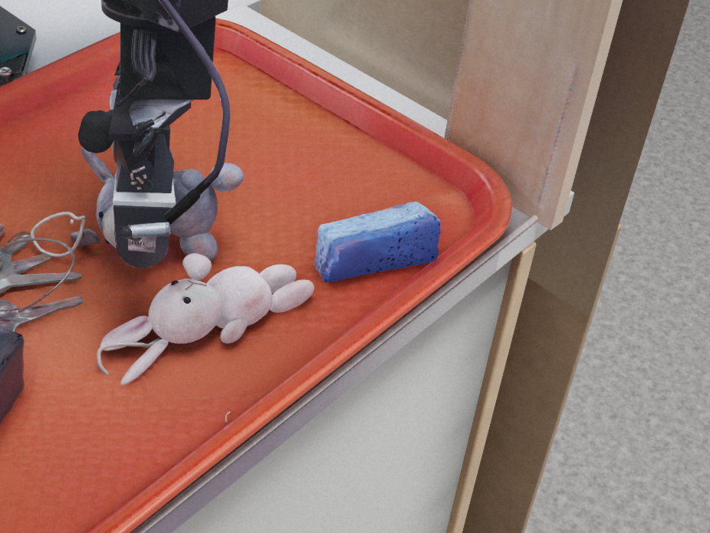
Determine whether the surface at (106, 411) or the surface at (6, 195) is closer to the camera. The surface at (106, 411) is nearer.
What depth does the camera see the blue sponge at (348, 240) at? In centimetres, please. The blue sponge at (348, 240) sits about 63.7 cm away.
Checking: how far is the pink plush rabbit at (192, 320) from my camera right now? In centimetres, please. 59.0 cm from the camera.
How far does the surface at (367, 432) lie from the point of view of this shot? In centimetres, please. The camera is 70.9 cm from the surface at (367, 432).
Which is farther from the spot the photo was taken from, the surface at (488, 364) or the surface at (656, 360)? The surface at (656, 360).
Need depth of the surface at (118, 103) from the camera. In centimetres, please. I'd estimate 55.9 cm.
